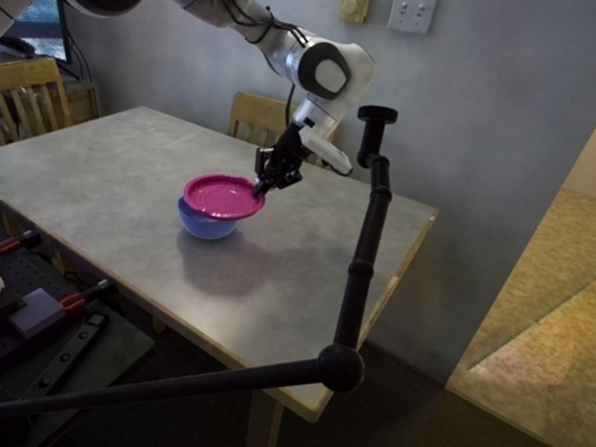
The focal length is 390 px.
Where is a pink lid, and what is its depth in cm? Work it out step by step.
Position in the image: (215, 198)
Edges: (183, 197), (265, 197)
Size in pixels = 265 − 183 = 82 px
Actual size ≈ 17.5 cm
Depth = focal length × actual size ÷ size in pixels = 390 × 17.5 ÷ 82 = 83.2 cm
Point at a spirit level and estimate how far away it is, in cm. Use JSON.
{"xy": [101, 321], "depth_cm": 69.6}
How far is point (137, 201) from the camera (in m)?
1.026
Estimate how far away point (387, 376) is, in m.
1.507
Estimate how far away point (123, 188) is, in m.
1.076
